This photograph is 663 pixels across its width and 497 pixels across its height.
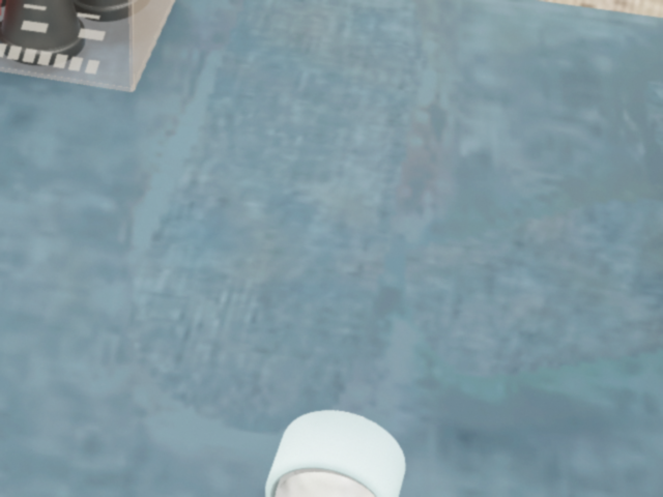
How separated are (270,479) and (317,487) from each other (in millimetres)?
15

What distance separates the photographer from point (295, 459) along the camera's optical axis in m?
0.311

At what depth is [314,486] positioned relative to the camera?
12.02 inches

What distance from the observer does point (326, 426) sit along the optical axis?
1.037 ft

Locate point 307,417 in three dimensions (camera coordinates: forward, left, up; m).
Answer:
(0.321, 0.006, -0.039)

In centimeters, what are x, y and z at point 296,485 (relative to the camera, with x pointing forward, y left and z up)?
(30.8, 0.8, -5.2)

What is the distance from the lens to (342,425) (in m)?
0.316

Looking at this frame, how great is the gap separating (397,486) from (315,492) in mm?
23

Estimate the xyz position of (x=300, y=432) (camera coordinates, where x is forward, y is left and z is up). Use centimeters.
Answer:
(31.8, 0.7, -4.2)

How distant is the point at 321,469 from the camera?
1.019 feet

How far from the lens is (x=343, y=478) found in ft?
1.009

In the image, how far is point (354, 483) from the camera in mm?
308

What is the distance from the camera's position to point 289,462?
1.023ft

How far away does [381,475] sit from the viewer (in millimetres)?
312
